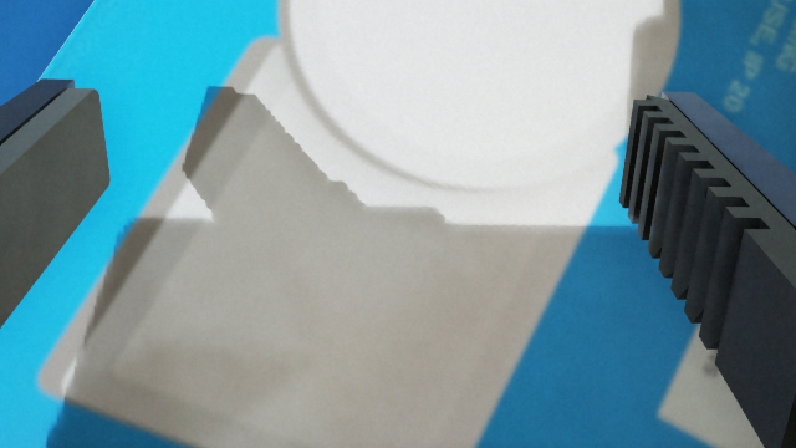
The spot at pixel (551, 188) sits 38 mm from the gripper's fingertips.
In this image, the spot at pixel (286, 340) sits on the gripper's left.
In my own camera frame, to point at the spot at pixel (286, 340) I have to go down.
The lateral shift required before the jaws line up with the spot at pixel (335, 92) is 6 mm left.
The fingertips would draw even with the spot at pixel (286, 340) after a forward move of 9 mm.
